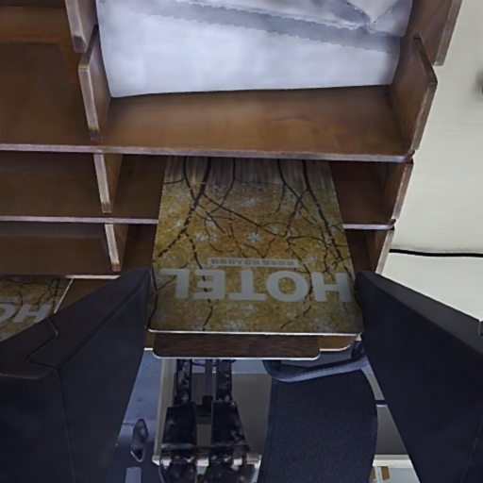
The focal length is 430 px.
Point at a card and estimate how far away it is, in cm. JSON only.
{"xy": [217, 230], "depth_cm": 12.1}
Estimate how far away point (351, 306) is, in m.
0.11
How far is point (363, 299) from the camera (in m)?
0.10
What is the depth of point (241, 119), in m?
0.14
